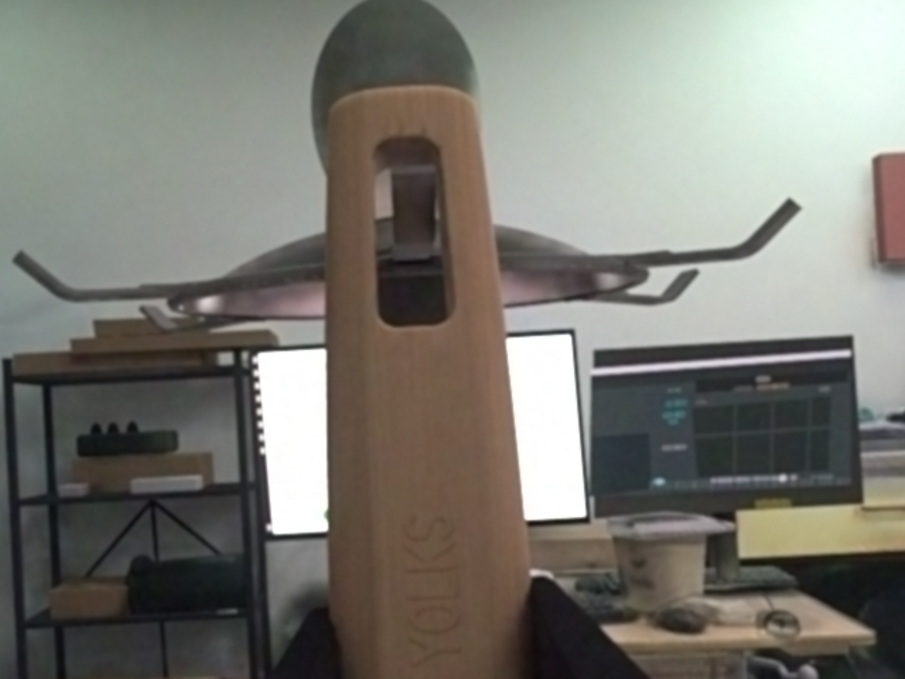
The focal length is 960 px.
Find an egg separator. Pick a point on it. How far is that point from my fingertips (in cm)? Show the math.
Where the fingertips would meet: pixel (430, 630), depth ~ 11.6 cm
Egg separator: pixel (468, 625), depth ~ 10.3 cm
Forward = object depth - fingertip depth = 10.3 - 11.6 = -1.3 cm
Right of the fingertips ~ 0.3 cm
Down from the fingertips ~ -0.3 cm
Distance = sqrt(forward**2 + right**2 + down**2) = sqrt((-1.3)**2 + 0.3**2 + (-0.3)**2) = 1.4 cm
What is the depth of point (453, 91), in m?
0.107
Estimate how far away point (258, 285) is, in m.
0.136
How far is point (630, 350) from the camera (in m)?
1.876
